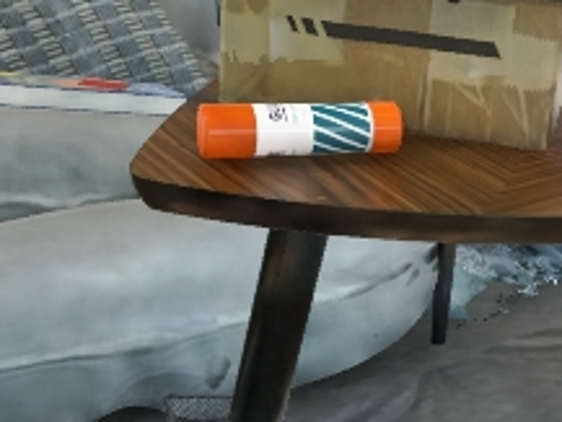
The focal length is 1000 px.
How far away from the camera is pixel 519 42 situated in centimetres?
54.6

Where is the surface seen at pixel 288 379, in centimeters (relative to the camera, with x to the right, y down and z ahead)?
(0.6, 10.1, 61.5)

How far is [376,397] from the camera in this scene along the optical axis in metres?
1.186

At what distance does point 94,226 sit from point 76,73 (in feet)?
2.578

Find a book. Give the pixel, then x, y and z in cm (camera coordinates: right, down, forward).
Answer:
[45,89], at (-28.7, -15.3, 133.7)

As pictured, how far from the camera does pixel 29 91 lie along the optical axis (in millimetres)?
1332

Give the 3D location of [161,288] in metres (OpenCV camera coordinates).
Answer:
(-0.119, 0.080, 1.087)

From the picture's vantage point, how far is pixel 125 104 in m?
1.372

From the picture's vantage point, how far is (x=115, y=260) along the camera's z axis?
3.600 feet

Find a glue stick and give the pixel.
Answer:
[293,125]

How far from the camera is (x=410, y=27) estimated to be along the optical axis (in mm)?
558

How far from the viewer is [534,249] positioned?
151.9cm

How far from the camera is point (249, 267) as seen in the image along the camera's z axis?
113.8 cm

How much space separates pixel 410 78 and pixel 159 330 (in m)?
0.579

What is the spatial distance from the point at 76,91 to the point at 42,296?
1.265ft
